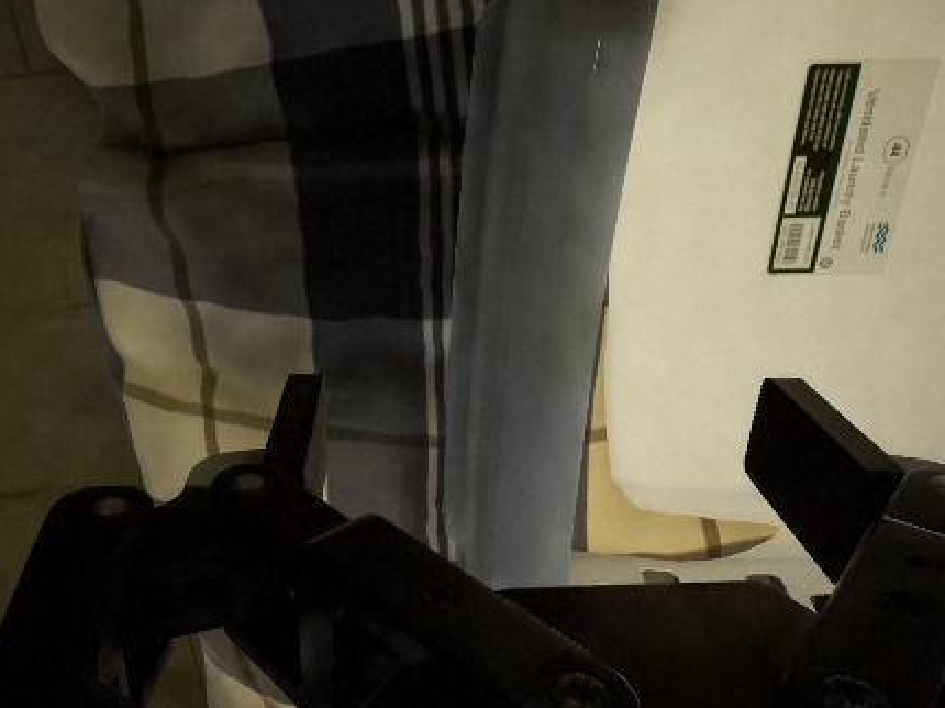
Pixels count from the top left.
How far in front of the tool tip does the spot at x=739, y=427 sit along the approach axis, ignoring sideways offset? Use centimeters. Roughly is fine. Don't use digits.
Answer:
twenty-five centimetres
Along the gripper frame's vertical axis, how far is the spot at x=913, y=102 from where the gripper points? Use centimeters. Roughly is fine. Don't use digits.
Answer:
up three centimetres
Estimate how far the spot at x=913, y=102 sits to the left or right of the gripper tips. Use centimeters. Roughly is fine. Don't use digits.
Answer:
right twenty-two centimetres
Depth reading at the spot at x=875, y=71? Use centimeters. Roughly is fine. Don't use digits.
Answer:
thirty-eight centimetres
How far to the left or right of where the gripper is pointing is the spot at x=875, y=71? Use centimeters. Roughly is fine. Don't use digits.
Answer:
right twenty centimetres
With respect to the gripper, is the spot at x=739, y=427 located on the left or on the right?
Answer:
right
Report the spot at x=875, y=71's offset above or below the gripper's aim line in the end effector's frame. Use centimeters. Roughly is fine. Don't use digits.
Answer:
up four centimetres
